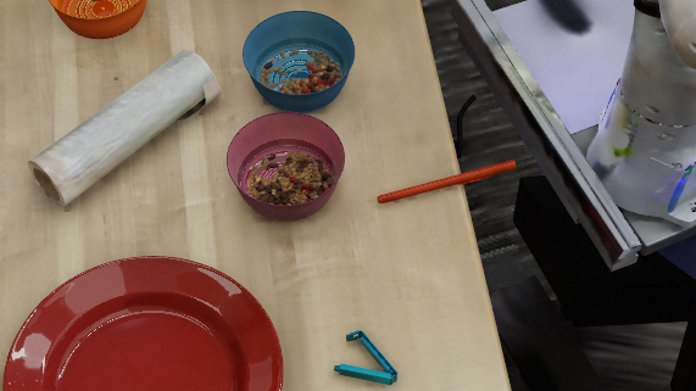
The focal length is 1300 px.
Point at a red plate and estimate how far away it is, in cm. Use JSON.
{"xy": [132, 352], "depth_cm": 124.0}
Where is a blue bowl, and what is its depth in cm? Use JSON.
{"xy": [273, 37], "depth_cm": 142.4}
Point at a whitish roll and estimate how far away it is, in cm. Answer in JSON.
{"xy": [143, 106], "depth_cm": 133.7}
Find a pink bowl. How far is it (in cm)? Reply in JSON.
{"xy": [327, 141], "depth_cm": 133.8}
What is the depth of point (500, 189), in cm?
253.0
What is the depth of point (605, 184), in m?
1.50
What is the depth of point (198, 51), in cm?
144.6
